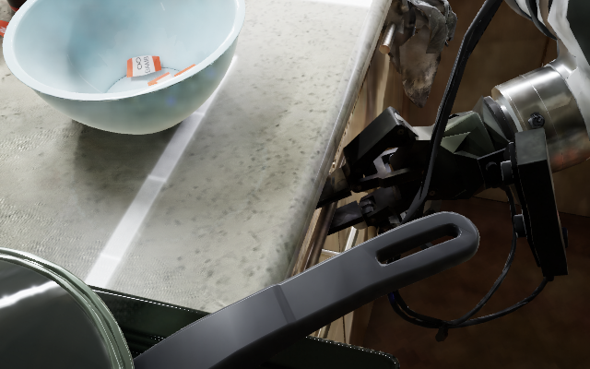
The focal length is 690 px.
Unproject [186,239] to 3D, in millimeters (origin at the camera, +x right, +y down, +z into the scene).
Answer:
(-76, 39, 488)

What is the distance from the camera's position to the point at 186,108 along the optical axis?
514 millimetres

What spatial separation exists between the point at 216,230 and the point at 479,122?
0.776 ft

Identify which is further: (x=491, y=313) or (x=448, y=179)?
(x=491, y=313)

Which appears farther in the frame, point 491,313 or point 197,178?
point 491,313

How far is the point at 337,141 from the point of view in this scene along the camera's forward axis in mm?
560

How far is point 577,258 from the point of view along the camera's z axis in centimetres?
146.5

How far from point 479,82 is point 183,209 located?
0.861 metres

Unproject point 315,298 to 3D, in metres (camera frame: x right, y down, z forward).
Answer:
(0.008, 0.045, 0.274)

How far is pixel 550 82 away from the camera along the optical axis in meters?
0.553

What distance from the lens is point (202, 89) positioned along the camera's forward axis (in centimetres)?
50.6

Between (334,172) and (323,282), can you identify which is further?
(334,172)

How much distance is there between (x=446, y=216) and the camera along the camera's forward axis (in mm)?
290

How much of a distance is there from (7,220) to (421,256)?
0.352 m

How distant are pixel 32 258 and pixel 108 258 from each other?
0.184m

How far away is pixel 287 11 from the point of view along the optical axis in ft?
2.164

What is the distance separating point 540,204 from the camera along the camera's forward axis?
51.0 cm
